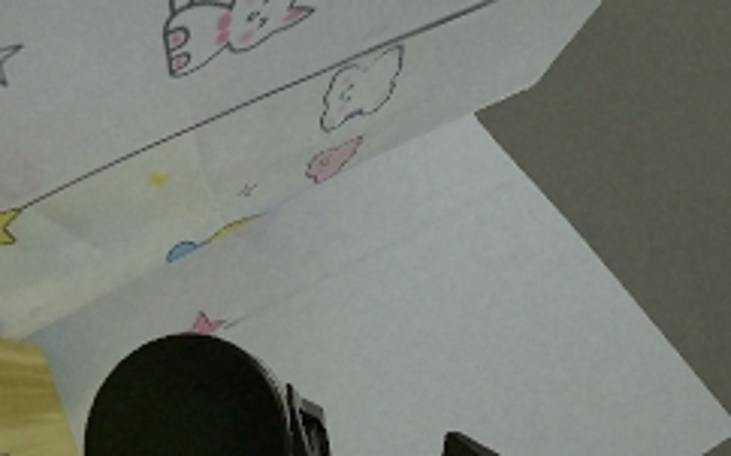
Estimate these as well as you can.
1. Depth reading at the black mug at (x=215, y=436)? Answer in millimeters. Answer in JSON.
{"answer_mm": 156}
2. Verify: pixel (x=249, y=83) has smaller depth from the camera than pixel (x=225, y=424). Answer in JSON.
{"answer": false}
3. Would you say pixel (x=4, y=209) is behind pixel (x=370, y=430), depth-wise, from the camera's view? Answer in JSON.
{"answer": false}
